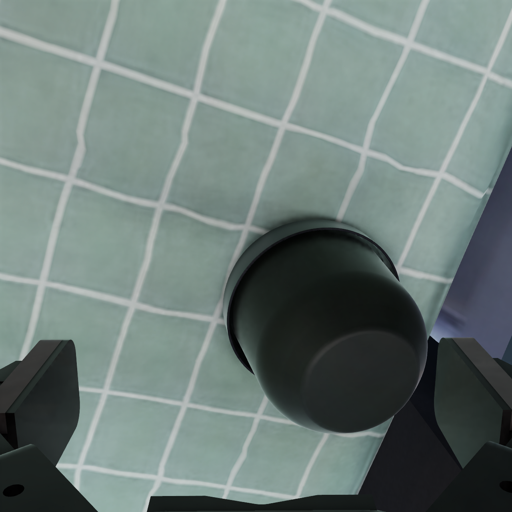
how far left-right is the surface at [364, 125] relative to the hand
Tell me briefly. Looks like 47 mm right.
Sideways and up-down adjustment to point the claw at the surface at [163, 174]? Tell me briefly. Correction is 38 mm left and 33 mm up.
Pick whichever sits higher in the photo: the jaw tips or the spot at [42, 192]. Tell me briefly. The spot at [42, 192] is higher in the photo.
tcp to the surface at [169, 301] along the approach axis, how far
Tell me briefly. 124 mm or so.
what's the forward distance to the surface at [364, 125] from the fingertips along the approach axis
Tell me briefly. I'd say 129 mm.
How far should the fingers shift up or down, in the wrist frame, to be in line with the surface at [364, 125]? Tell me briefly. Jog 53 mm up.
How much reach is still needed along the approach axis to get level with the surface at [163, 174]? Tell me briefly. 116 mm along the approach axis.
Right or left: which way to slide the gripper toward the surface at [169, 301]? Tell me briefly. I'd say left.
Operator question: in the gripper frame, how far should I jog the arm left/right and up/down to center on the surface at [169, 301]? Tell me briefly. It's 38 mm left and 25 mm down.
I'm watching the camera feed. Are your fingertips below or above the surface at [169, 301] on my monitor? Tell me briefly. In the 2D image, the fingertips are below the surface at [169, 301].
